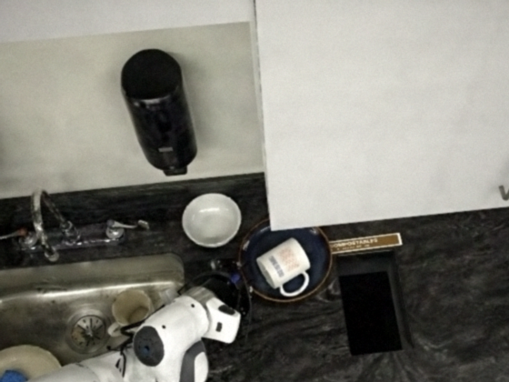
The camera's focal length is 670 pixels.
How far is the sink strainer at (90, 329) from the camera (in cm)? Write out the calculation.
Actual span ~ 8.2 cm
Opposite edges: (76, 344), (100, 320)
Span in the image = sqrt((100 - 76)**2 + (344 - 320)**2) = 34 px
Distance from the camera = focal length * actual span / span in the image = 670 * 8.2 / 34 = 161.6 cm
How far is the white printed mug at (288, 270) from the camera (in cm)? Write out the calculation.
Actual span ~ 11.9 cm
Opposite edges: (274, 247), (301, 291)
Span in the image = sqrt((301 - 274)**2 + (291 - 247)**2) = 52 px
Distance from the camera = focal length * actual span / span in the image = 670 * 11.9 / 52 = 153.3 cm
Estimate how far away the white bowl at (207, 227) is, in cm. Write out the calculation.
Actual span ~ 13.7 cm
Opposite edges: (191, 239), (232, 199)
Span in the image = sqrt((232 - 191)**2 + (239 - 199)**2) = 57 px
Distance from the camera = focal length * actual span / span in the image = 670 * 13.7 / 57 = 161.0 cm
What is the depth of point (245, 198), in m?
1.665
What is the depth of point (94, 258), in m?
1.598
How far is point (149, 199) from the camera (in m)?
1.612
